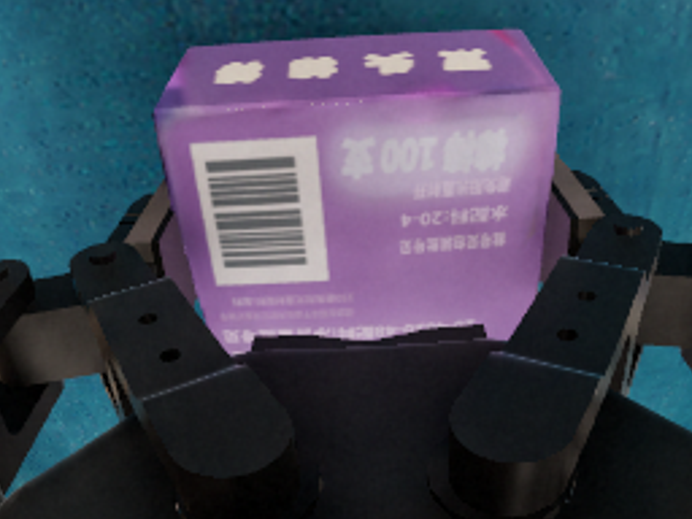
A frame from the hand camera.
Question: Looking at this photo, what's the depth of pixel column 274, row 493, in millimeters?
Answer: Roughly 61 millimeters

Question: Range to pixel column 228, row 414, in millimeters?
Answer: Roughly 65 millimeters

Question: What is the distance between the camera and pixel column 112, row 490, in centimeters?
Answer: Roughly 6.7 centimeters

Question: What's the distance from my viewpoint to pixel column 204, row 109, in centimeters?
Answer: Roughly 11.4 centimeters

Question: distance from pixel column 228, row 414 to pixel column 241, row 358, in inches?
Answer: Roughly 0.9 inches

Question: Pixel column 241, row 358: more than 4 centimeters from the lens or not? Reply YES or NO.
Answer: YES

